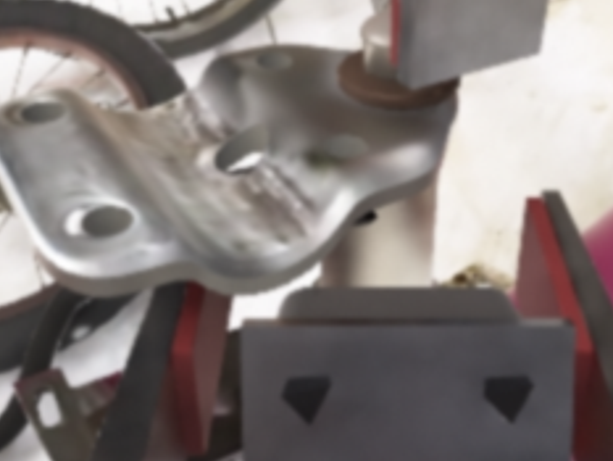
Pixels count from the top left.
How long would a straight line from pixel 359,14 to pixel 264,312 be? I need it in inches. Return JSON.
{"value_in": 17}
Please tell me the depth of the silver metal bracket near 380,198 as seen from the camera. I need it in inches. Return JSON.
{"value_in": 5}
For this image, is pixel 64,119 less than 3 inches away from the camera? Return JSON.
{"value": false}
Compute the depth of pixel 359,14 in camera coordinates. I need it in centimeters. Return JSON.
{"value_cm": 101}
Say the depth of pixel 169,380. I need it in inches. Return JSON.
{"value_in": 5}
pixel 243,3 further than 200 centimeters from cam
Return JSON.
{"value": false}
